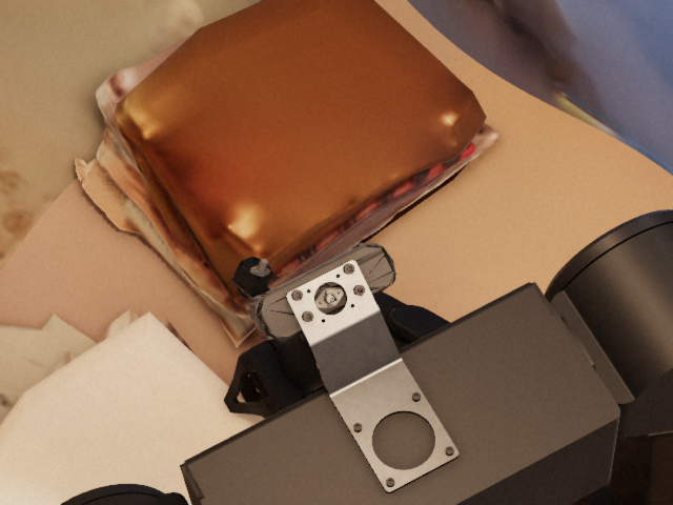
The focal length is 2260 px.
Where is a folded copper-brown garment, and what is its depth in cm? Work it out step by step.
Position in the image: (350, 80)
Opposite edges: (169, 197), (413, 36)
Size in pixels = sqrt((413 - 169)^2 + (197 - 36)^2) = 292 px
True size: about 29.5 cm
Depth = focal length * true size / size in pixels = 2260 * 29.5 / 292 = 228.3 cm
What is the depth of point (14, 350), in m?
2.23
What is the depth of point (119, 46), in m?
2.40
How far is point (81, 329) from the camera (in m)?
2.25
